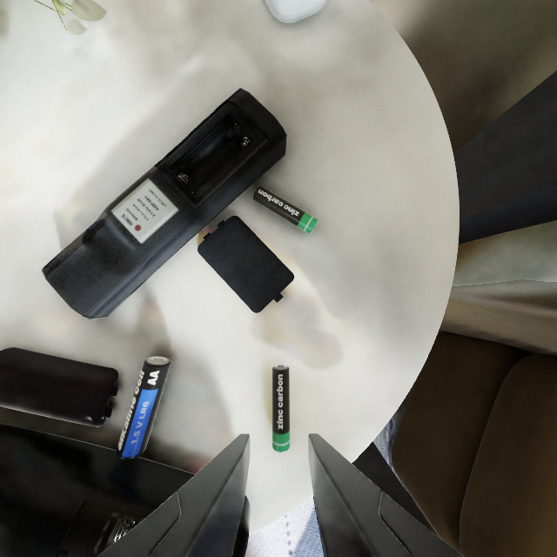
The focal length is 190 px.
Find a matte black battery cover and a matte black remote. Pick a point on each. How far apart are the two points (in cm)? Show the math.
Matte black battery cover: pixel (221, 253), depth ≈ 12.3 cm
Matte black remote: pixel (116, 266), depth ≈ 10.7 cm
Offset in the image plane ≈ 5.4 cm
Depth offset = 12.3 - 10.7 = 1.6 cm
Distance = sqrt(offset in the image plane^2 + depth offset^2) = sqrt(5.4^2 + 1.6^2) = 5.6 cm
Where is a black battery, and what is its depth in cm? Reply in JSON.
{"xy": [281, 393], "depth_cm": 10.8}
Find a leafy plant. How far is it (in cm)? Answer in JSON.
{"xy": [83, 6], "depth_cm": 11.9}
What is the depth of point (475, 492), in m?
0.394
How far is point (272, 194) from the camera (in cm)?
12.0
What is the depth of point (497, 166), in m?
0.244
